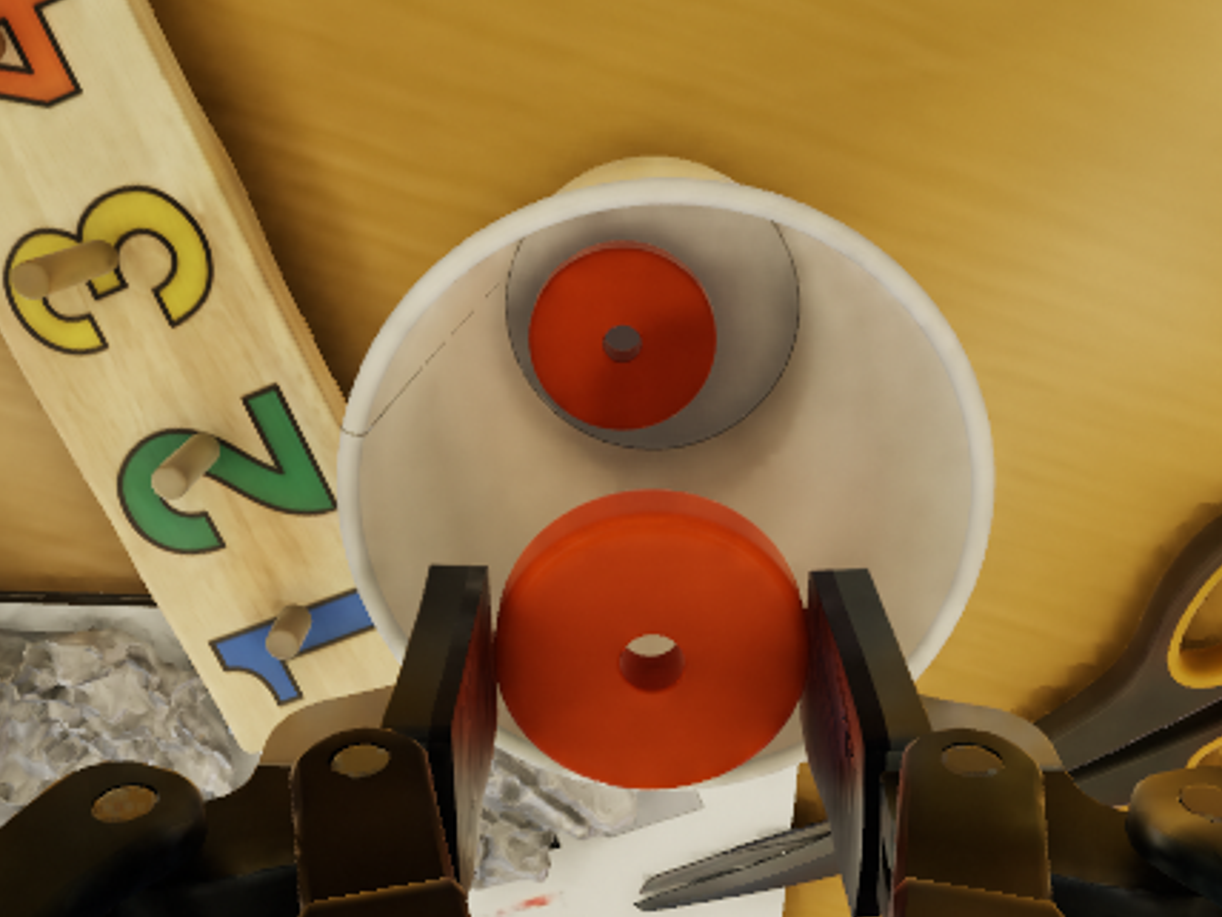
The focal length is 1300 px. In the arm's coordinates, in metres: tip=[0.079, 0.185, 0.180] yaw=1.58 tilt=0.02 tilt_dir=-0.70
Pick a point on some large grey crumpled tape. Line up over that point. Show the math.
Large grey crumpled tape: at (52, 689)
Going straight down, the gripper lands at: (641, 360)
Gap right in the picture ≈ -0.131 m
Gap up in the picture ≈ -0.076 m
Picture right, in the arm's axes = (cos(yaw), sin(yaw)) = (cos(1.58), sin(1.58)) = (-0.009, 1.000)
Picture up, in the arm's axes = (-sin(yaw), cos(yaw)) = (-1.000, -0.009)
Move = gap right * picture right + gap up * picture up = -0.131 * (-0.009, 1.000) + (-0.076) * (-1.000, -0.009) = (0.077, -0.130) m
Target = tip + move = (0.079, 0.185) + (0.077, -0.130) = (0.156, 0.055) m
Distance to move = sqrt(0.077^2 + (-0.130)^2) = 0.151 m
Lined up to begin with (within 0.02 m)? 0.151 >= 0.02, so no
